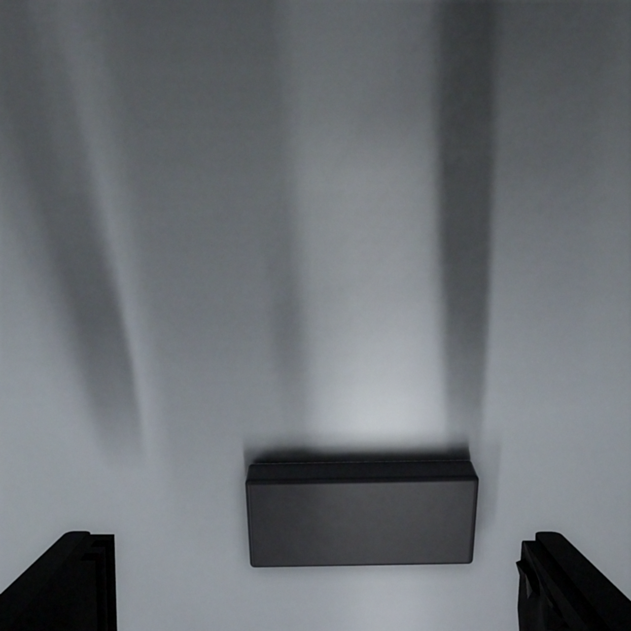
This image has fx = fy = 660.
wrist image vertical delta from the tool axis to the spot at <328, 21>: Up by 8.3 cm
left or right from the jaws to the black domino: Right
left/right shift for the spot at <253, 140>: Left by 1.0 cm
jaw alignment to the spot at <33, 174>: Left by 4.6 cm, up by 6.1 cm
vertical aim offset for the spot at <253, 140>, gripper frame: Up by 6.6 cm
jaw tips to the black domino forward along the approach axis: 2.8 cm
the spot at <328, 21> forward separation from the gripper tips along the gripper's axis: 1.5 cm
